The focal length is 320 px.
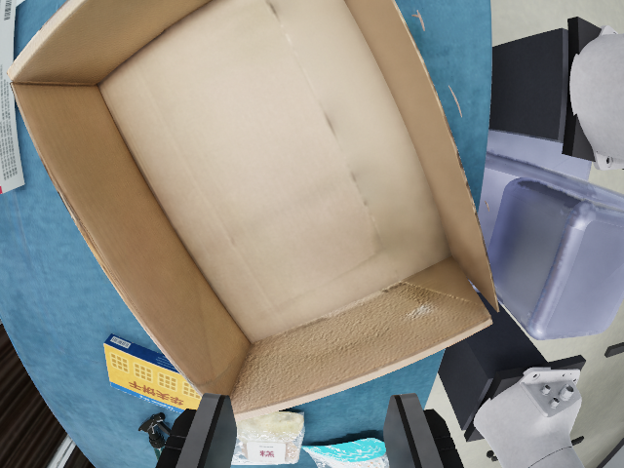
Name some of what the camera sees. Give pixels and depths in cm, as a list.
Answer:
- green spray bottle [154, 441]: 44.0 cm
- cardboard box [297, 130]: 29.0 cm

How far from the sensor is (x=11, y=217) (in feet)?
1.06

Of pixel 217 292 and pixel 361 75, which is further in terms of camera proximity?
pixel 217 292

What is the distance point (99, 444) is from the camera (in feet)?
1.68

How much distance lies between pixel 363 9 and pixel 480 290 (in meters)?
0.27

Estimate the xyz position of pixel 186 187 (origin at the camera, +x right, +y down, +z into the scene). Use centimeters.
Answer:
(-12.7, -4.7, 30.9)

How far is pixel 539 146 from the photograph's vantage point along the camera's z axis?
2.064 ft

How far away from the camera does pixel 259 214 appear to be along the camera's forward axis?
31.9 cm

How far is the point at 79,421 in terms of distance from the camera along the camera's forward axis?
48.4cm

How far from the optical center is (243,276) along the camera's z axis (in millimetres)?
344

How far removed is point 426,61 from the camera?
10.52 inches

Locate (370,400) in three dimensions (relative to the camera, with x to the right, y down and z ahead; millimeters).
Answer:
(84, 241, 422)

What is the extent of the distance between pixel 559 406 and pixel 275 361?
1.450ft

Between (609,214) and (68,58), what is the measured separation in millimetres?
618

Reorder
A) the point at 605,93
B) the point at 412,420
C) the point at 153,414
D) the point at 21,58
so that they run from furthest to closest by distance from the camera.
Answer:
the point at 153,414
the point at 605,93
the point at 21,58
the point at 412,420

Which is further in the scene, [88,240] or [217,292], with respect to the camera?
[217,292]

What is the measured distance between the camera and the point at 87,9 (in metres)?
0.16

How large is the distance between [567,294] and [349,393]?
33.1 centimetres
